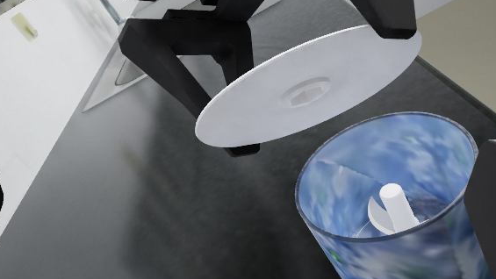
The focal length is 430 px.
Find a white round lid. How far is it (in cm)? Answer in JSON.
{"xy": [319, 65], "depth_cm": 13.5}
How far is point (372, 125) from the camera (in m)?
0.248
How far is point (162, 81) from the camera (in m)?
0.193
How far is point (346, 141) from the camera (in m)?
0.253
